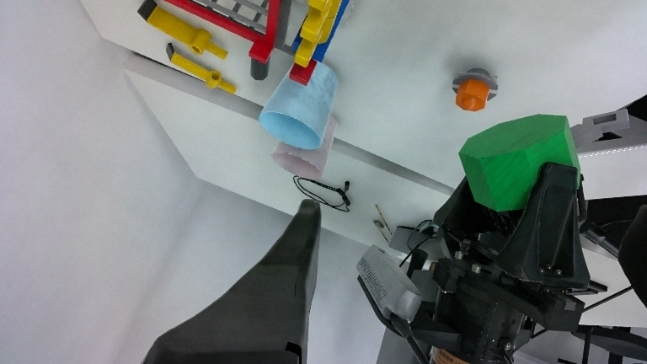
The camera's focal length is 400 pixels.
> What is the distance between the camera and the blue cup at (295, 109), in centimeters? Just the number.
41.5
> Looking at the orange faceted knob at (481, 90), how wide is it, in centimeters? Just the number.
4.0
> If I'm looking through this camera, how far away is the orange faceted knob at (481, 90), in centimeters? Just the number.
35.9
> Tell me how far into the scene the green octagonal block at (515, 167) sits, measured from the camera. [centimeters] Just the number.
24.9
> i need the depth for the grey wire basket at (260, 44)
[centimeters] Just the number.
33.9
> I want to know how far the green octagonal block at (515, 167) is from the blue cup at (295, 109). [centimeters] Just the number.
23.2
